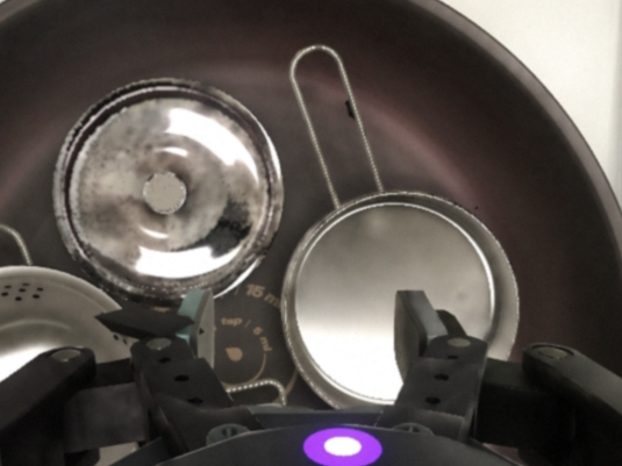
**depth of pixel (x=233, y=178)
In cm, please. Roughly is fine.**
30

**Give the depth of the small steel pan at (x=340, y=281) relative to the camera. In cm, please. Roughly is fine.**
32

**depth from camera for the domed lid at (x=141, y=198)
In cm, please. Roughly is fine.**
30

**Report the point-to-point distance between the small steel pan at (x=340, y=281) and the domed lid at (x=141, y=198). In cm, please. Roughly is fine.**
9

**From the camera, how far is pixel (x=507, y=391)? In cm, please. Roughly is fine.**
15

**Does the camera see pixel (x=445, y=216) at a greater distance than pixel (x=90, y=457)? Answer yes or no.**
Yes.

**What's the range from the camera to pixel (x=258, y=365)? In cm, please. Roughly is fine.**
32

**Depth to pixel (x=81, y=260), please. In cm, please. Roughly is fine.**
31

